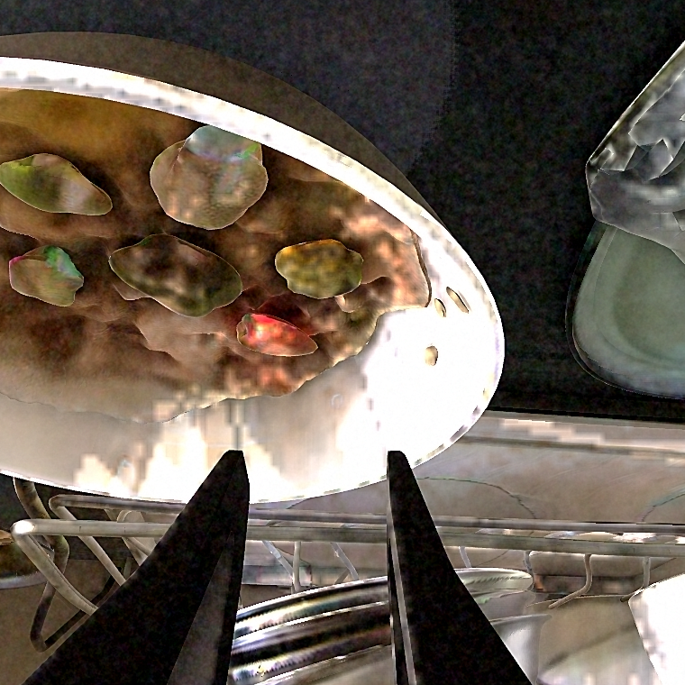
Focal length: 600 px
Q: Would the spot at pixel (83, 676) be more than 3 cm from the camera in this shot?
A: Yes.
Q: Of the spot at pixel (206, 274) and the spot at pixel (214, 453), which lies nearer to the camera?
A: spot at pixel (206, 274)
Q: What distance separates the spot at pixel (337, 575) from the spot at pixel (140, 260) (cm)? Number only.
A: 42.0
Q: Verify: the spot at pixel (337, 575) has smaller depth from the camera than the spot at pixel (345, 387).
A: No.
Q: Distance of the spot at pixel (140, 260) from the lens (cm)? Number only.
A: 14.0
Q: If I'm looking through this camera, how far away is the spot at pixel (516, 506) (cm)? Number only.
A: 37.5
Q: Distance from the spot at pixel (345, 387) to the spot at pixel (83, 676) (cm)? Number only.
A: 11.8
